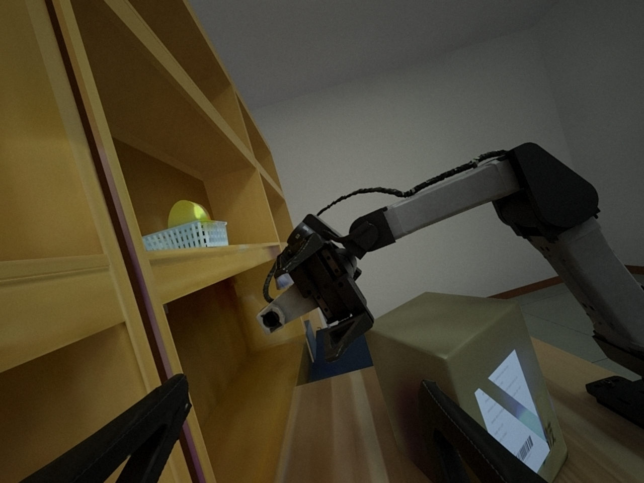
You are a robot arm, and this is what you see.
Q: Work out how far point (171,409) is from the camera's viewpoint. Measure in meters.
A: About 0.073 meters from the camera.
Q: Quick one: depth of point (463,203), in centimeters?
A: Roughly 31.3 centimeters.
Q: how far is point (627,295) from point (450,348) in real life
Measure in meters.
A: About 0.251 meters apart.
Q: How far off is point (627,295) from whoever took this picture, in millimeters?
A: It's roughly 281 millimeters from the lens.
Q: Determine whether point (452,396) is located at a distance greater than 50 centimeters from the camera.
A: No
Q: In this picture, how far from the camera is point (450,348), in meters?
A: Around 0.267 meters.
